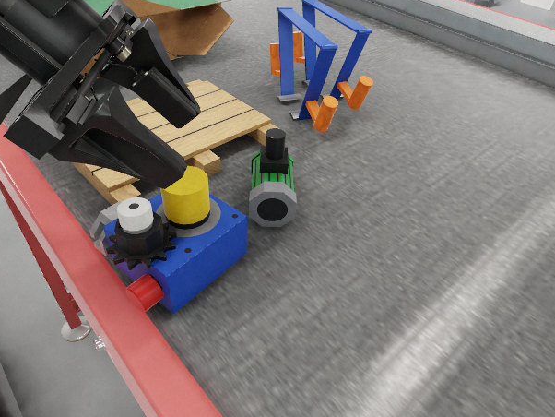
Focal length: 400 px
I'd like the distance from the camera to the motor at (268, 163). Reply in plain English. It's about 17.6 inches away.
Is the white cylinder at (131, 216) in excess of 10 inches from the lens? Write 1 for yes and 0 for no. 1
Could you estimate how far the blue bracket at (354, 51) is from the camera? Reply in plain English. Somewhere near 24.3 inches.
